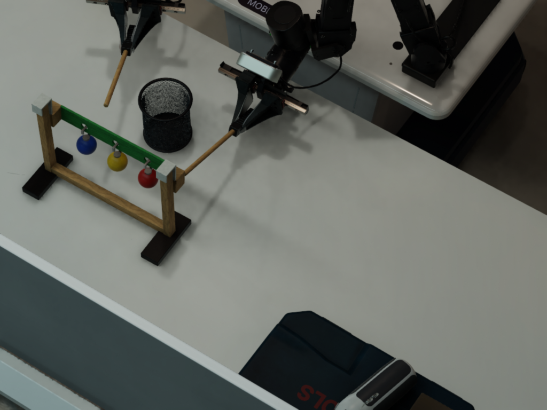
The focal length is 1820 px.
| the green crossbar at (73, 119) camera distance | 2.96m |
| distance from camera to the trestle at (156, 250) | 2.97m |
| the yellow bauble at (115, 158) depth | 2.96m |
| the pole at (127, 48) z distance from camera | 3.06m |
